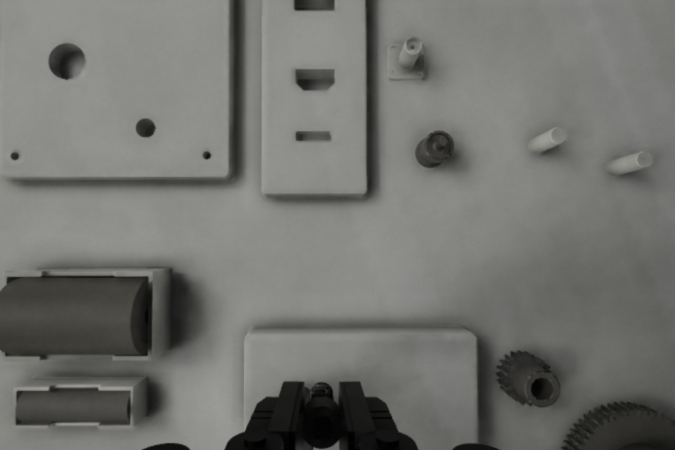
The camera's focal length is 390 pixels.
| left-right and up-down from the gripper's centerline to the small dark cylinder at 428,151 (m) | right by 0.049; up by 0.098 |
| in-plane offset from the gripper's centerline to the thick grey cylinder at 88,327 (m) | left by 0.093; up by 0.022 |
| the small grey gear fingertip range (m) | 0.101 |
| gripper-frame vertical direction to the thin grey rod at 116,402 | down |
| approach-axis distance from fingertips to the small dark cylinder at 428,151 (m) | 0.055 |
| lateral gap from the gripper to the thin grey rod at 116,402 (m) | left by 0.092 |
